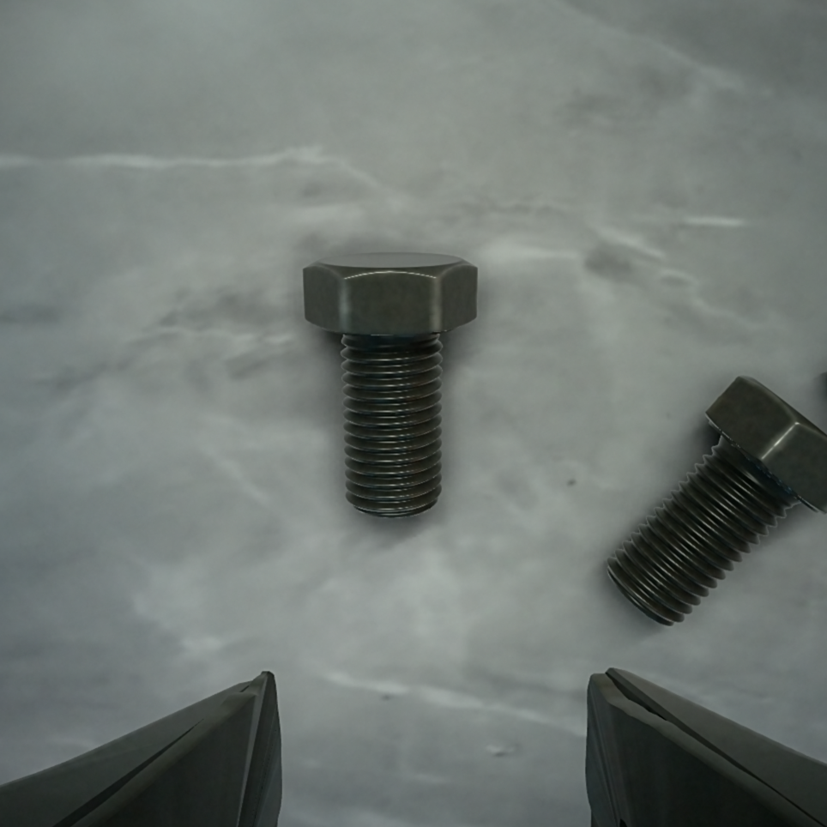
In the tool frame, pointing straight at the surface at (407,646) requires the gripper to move down.
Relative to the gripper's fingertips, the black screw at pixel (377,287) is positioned 7 millimeters left, 40 millimeters up and 49 millimeters forward.
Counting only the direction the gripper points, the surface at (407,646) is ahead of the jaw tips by 70 millimeters.
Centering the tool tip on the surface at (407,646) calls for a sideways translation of 4 millimeters left.
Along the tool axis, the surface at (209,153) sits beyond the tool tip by 74 millimeters.
